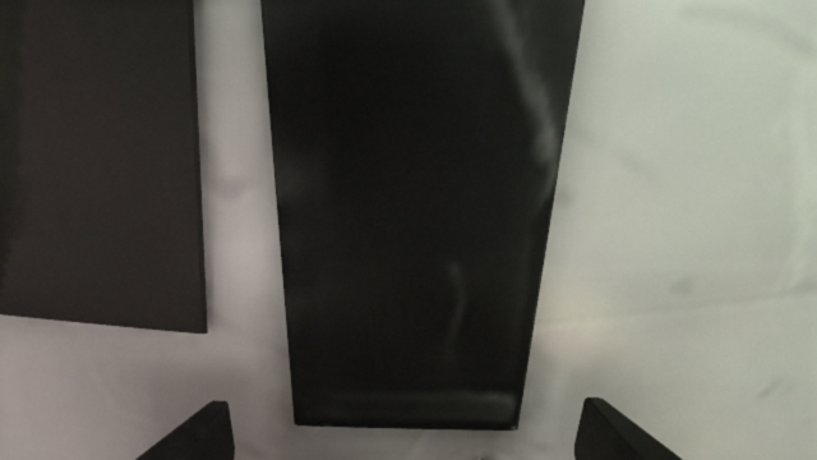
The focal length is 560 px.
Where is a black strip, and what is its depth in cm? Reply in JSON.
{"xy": [472, 87], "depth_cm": 8.7}
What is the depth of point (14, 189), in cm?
9.5
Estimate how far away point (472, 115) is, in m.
0.089
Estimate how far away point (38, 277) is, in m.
0.102
